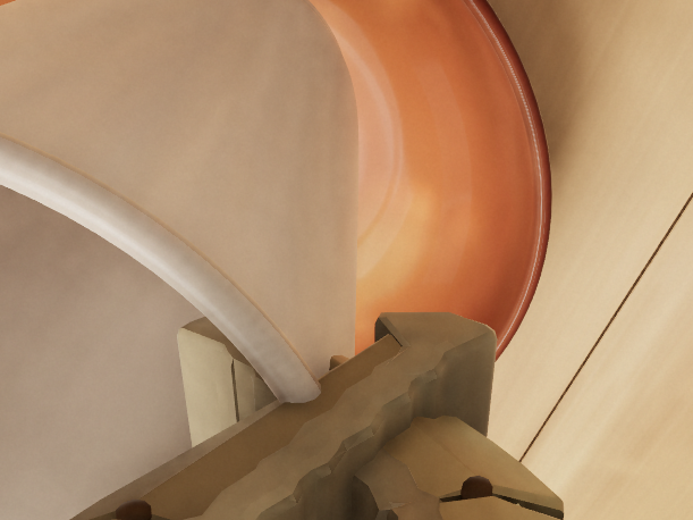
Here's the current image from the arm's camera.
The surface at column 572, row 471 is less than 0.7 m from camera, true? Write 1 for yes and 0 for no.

1

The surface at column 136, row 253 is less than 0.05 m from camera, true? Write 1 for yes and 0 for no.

0

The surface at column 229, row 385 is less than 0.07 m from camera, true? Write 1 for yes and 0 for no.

0

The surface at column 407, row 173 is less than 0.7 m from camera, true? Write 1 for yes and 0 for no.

1

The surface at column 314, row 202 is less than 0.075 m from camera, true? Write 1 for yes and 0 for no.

0

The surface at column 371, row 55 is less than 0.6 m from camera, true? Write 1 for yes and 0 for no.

1

